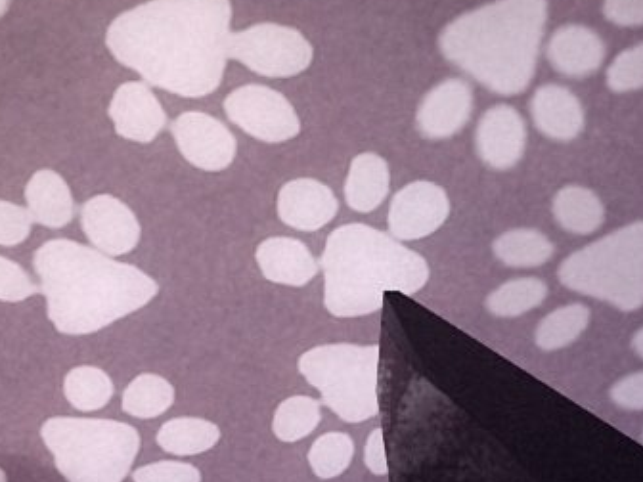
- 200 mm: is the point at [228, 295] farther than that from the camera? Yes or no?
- Yes.
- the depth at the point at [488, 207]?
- 274 mm.
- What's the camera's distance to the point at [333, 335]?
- 283 mm.
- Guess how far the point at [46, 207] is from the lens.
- 261 mm.
